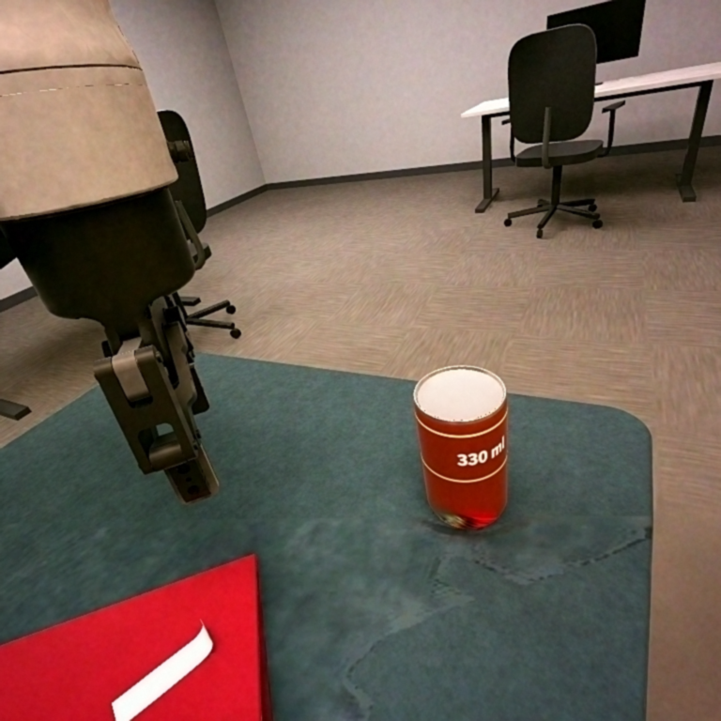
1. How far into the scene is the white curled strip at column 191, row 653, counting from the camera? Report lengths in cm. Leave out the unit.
28.3
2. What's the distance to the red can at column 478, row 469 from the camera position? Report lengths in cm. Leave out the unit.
30.5
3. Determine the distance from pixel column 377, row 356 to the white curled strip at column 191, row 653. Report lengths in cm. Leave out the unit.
172.5
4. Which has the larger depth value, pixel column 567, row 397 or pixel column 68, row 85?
pixel column 567, row 397
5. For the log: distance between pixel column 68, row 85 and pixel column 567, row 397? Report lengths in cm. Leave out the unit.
162.6
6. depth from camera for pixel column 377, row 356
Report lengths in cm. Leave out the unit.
198.4
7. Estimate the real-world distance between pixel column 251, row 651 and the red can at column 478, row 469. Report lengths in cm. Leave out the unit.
19.1
